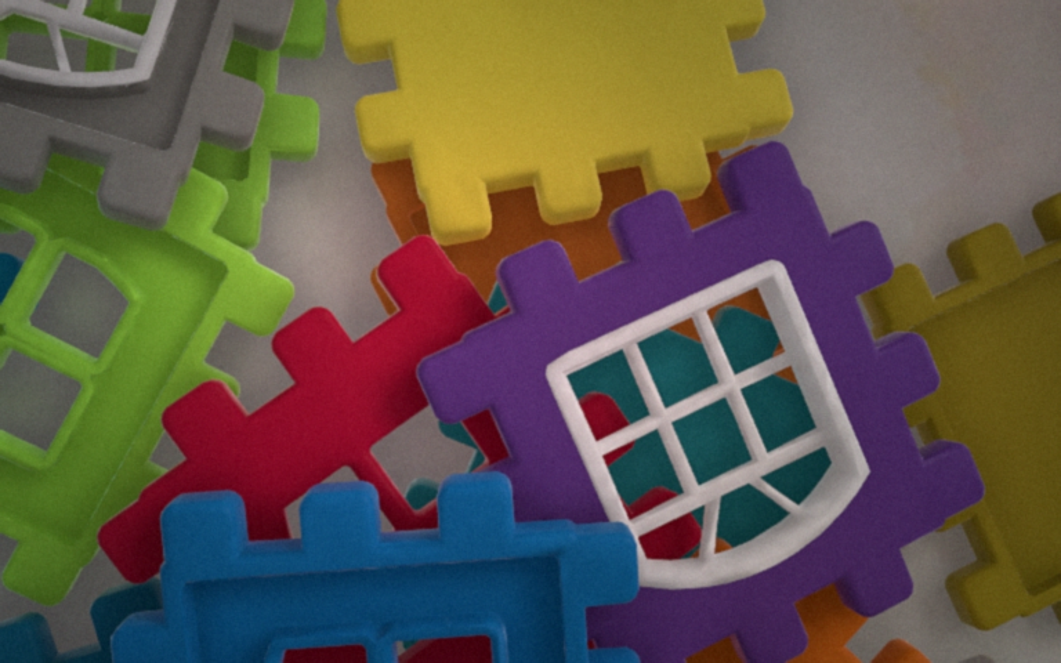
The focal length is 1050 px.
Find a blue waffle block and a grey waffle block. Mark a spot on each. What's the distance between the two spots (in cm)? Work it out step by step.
Blue waffle block: at (207, 583), depth: about 11.2 cm
Grey waffle block: at (209, 105), depth: about 12.4 cm
Difference in the image plane: about 5.3 cm
Depth difference = 12.4 - 11.2 = 1.2 cm
Straight-line distance = sqrt(difference in the image plane^2 + depth difference^2) = sqrt(5.3^2 + 1.2^2) = 5.4 cm
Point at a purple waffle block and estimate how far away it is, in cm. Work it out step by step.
Location: (775, 221)
Edges: (609, 215), (802, 653)
Apparent size = sqrt((802 - 609)^2 + (653 - 215)^2) = 479 px
Actual size: about 5.5 cm
Depth = focal length * actual size / apparent size = 1050 * 5.5 / 479 = 12.1 cm
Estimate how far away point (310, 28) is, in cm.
13.8
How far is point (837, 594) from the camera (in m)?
0.13
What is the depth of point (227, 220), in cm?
13.3
